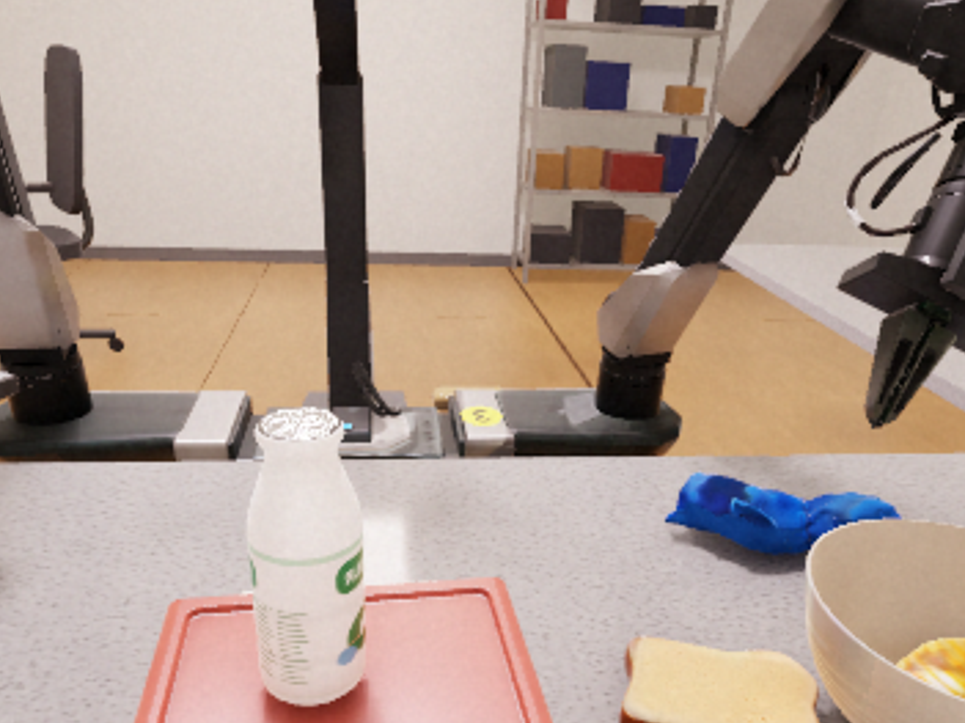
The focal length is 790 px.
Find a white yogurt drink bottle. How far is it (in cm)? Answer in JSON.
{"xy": [298, 529], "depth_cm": 33.3}
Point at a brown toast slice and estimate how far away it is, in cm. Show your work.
Location: (773, 702)
Endpoints: (624, 698), (819, 722)
Apparent size = sqrt((819 - 624)^2 + (722 - 698)^2) = 196 px
True size ≈ 11.3 cm
Distance from the camera = focal length * true size / apparent size = 790 * 11.3 / 196 = 45.5 cm
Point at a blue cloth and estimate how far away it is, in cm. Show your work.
Location: (743, 512)
Endpoints: (779, 552), (786, 495)
Apparent size = sqrt((786 - 779)^2 + (552 - 495)^2) = 57 px
True size ≈ 4.8 cm
Distance from the camera = focal length * true size / apparent size = 790 * 4.8 / 57 = 66.5 cm
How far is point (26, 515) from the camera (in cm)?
67.1
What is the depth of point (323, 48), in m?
0.780
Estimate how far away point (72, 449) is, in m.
0.831
